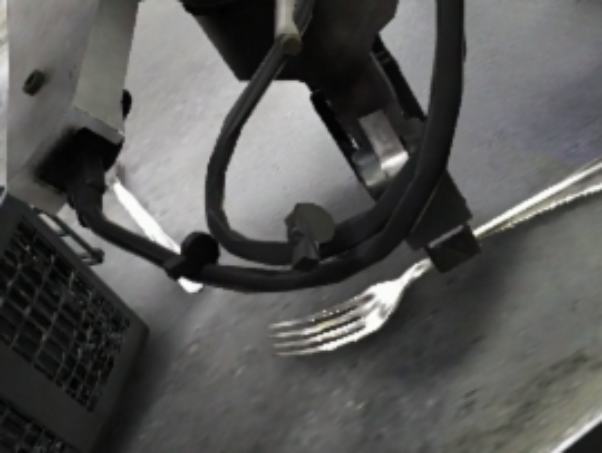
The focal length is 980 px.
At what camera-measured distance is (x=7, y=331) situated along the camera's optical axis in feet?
1.68

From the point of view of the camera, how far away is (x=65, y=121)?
27.8 centimetres

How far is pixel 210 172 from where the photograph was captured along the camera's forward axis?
0.25 metres

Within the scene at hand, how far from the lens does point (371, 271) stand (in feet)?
1.57

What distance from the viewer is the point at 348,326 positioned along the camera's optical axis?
1.503 feet

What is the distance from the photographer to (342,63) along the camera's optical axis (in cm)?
33.1

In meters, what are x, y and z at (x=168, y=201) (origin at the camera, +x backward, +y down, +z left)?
(-0.599, -0.015, 0.080)

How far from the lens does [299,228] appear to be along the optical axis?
0.20 meters

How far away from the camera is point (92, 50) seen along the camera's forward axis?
0.29m

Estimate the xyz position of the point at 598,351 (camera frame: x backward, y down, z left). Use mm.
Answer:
(-388, 50, -120)

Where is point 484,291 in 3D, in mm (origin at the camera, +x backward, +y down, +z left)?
(-436, 29, -83)

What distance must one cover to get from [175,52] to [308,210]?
53.5 cm

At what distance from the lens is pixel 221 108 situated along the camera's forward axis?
0.64 meters

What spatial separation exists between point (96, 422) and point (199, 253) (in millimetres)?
276
